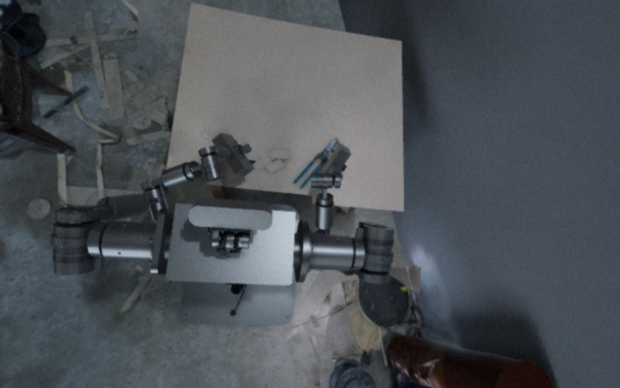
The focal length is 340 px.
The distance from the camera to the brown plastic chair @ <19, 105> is 166 centimetres.
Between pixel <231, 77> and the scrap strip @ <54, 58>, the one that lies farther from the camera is the scrap strip @ <54, 58>.
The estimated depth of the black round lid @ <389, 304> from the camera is 214 centimetres.
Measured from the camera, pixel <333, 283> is 211 centimetres away.
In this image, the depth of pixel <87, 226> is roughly 80 centimetres.
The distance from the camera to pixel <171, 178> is 105 centimetres.
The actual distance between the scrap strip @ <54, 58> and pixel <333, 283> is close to 226 centimetres.
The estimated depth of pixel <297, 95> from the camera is 150 centimetres.
